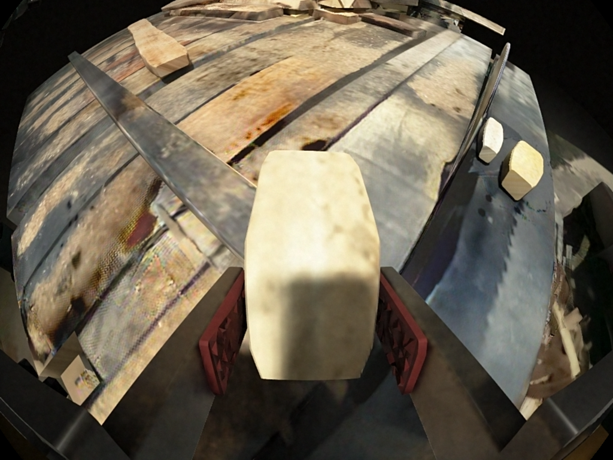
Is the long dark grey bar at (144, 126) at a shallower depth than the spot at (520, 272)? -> no
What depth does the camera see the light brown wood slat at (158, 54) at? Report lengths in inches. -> about 10.5in
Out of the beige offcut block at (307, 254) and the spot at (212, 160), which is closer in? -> the beige offcut block at (307, 254)
